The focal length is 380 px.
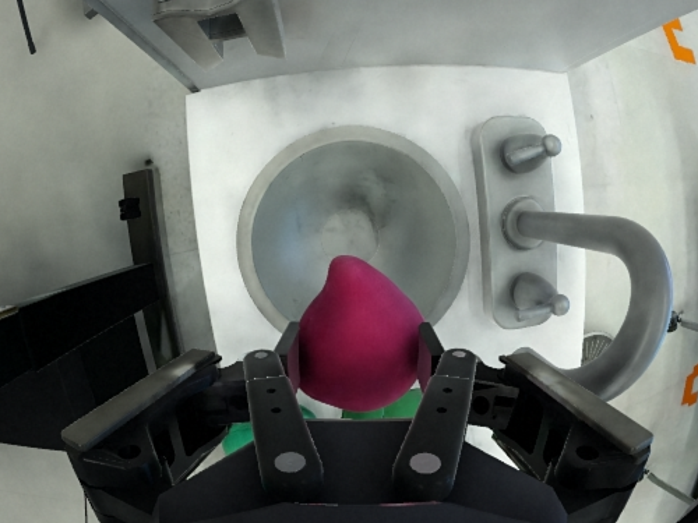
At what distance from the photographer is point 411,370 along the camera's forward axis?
5.92 inches

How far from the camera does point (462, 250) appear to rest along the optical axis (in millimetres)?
266

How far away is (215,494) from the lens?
61mm

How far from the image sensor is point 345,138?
25.3cm

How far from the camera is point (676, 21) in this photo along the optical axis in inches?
26.82

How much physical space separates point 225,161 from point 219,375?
0.182 m

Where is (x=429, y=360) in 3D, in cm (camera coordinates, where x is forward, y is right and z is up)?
(12.8, 2.8, -3.4)

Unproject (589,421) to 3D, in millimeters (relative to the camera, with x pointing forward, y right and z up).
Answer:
(73, 58, -38)

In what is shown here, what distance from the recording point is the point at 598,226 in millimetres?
158

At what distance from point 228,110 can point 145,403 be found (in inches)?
8.67

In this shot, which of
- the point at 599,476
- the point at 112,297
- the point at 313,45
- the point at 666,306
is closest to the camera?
the point at 599,476

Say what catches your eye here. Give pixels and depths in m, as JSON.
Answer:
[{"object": "tap knob", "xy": [528, 286], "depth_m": 0.238}, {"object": "pink plush radish", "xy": [360, 357], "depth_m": 0.138}, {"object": "tap spout", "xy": [630, 248], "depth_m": 0.131}]

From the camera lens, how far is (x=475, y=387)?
110mm

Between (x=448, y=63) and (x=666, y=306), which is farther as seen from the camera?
(x=448, y=63)

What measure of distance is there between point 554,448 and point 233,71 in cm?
26.3

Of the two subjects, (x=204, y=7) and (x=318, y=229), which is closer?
(x=204, y=7)

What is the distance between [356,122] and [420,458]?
0.232 metres

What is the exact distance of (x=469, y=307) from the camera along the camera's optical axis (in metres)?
0.274
